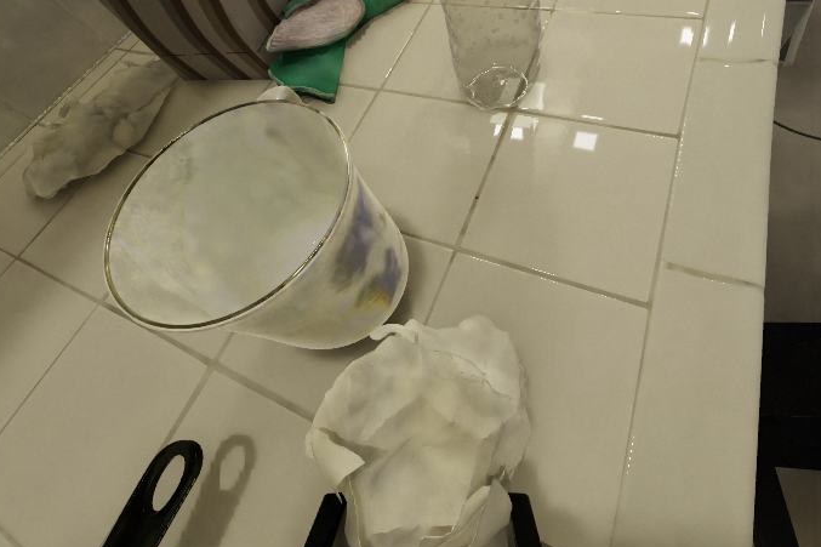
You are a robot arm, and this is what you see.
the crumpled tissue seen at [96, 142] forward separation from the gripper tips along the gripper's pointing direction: 21 cm
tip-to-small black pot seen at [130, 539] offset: left: 12 cm, then down: 4 cm, then forward: 3 cm
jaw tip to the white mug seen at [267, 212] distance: 15 cm
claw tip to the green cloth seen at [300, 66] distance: 32 cm
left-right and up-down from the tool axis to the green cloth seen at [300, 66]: left: 12 cm, then up: 19 cm
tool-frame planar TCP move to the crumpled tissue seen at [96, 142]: left: 29 cm, then up: 13 cm
